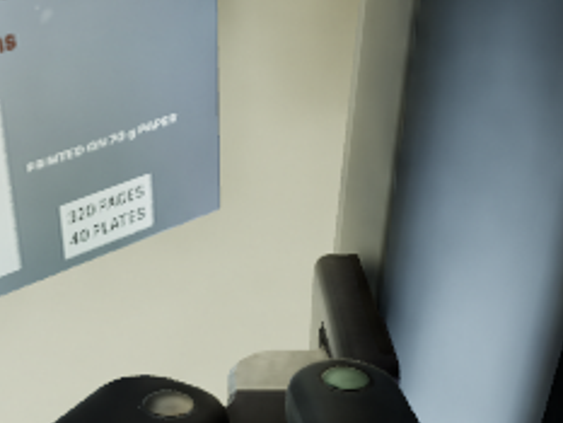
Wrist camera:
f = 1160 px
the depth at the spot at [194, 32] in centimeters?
approx. 17.2cm

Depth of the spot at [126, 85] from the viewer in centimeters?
approx. 16.9cm

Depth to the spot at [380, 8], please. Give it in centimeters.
approx. 14.4cm

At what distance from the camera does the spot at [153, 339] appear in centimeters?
approx. 24.4cm

